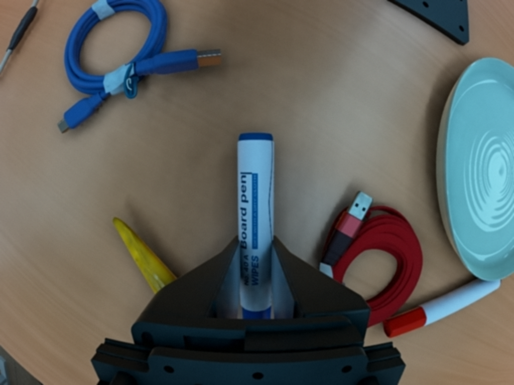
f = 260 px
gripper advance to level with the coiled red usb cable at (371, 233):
0.7 centimetres
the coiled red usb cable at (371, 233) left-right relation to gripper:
Right
